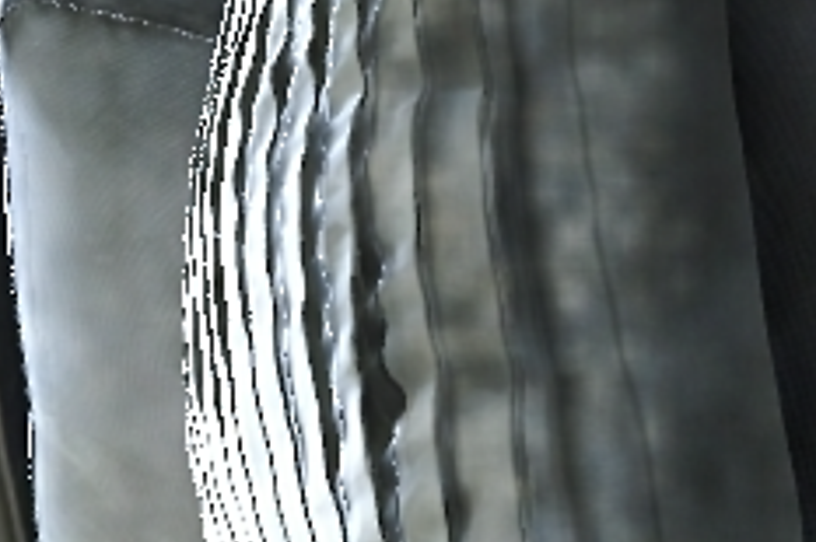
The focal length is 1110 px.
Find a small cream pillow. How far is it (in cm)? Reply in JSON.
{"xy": [397, 382], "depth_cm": 20.2}
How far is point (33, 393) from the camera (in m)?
0.856
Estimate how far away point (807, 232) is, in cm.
28.8
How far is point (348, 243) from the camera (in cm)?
21.8
